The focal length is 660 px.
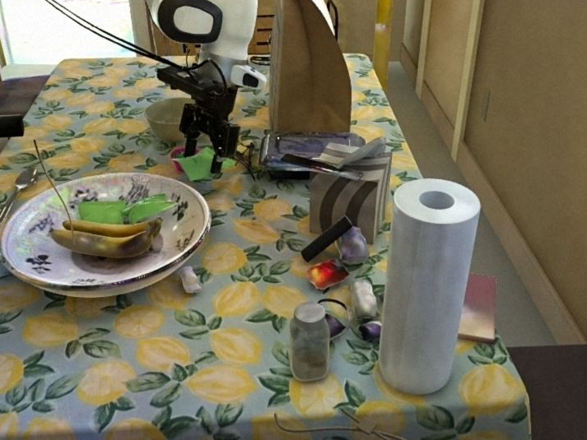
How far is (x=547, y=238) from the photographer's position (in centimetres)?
208.7

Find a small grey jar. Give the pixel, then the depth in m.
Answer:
[309,351], 0.861 m

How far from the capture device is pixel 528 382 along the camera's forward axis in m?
1.224

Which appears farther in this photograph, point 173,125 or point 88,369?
point 173,125

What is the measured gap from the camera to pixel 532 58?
2146 mm

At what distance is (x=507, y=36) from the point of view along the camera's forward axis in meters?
2.350

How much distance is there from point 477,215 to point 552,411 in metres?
0.606

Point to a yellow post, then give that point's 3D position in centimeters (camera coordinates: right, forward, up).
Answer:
(382, 23), at (35.5, 261.2, 78.6)

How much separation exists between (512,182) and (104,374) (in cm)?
182.3

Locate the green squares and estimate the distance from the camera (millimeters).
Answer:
(199, 167), 1271 millimeters

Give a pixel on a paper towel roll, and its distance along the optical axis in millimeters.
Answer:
(420, 315), 797 millimeters

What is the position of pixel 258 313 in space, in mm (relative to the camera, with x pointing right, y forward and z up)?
(-53, 1010, -144)

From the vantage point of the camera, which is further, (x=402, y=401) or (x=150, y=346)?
(x=150, y=346)

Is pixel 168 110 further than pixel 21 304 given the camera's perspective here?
Yes

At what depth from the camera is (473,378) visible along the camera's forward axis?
2.941 feet

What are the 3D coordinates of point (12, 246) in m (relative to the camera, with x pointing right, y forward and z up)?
(-0.454, 1.073, -0.042)

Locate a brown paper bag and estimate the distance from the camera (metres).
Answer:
[305,22], 1.356 metres

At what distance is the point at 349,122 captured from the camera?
57.71 inches

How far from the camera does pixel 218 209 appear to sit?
1.234 m

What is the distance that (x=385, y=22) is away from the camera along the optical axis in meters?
2.610

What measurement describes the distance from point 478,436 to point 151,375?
0.451m

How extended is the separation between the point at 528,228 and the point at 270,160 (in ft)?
4.124
